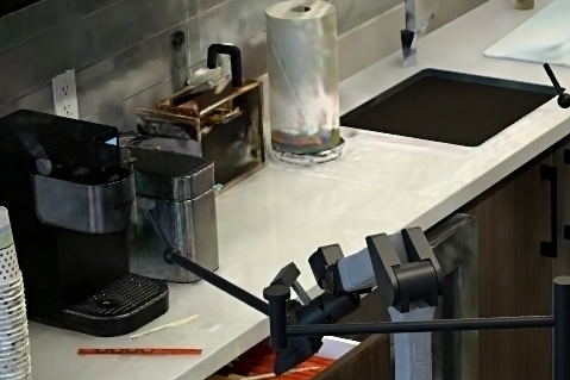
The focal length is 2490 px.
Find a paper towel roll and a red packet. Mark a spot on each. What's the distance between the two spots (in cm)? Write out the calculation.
Paper towel roll: pixel (301, 70), depth ≈ 524.2 cm
Red packet: pixel (85, 352), depth ≈ 443.9 cm
Offset across the image ≈ 67.6 cm
Depth offset = 524.2 - 443.9 = 80.3 cm
Total distance = sqrt(offset across the image^2 + depth offset^2) = sqrt(67.6^2 + 80.3^2) = 105.0 cm
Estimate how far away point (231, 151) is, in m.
5.197
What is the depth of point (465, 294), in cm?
519.6
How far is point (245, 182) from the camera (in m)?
5.233
